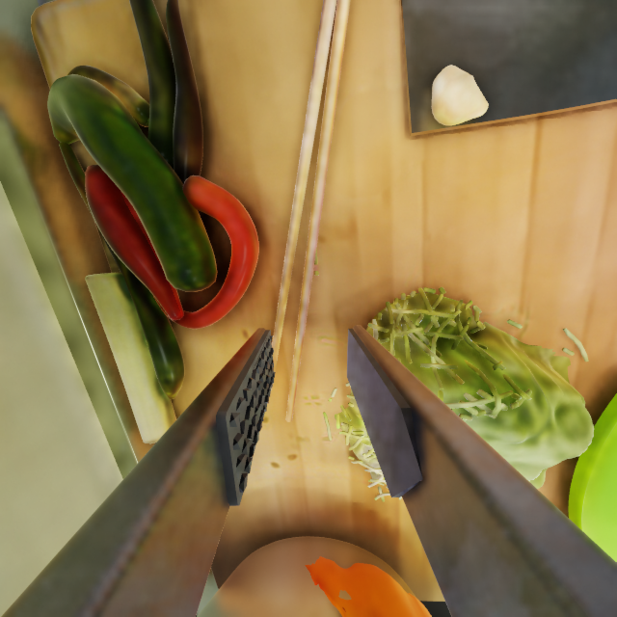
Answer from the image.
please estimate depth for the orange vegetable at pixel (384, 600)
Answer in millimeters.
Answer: 119mm.
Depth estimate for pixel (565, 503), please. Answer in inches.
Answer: 5.7in.
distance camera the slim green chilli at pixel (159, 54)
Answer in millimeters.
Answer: 92mm.
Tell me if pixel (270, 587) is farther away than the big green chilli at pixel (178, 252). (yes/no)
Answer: Yes.
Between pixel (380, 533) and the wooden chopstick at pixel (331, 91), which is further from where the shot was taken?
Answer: Pixel (380, 533).
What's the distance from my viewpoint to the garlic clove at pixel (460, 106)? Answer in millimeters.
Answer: 85mm.
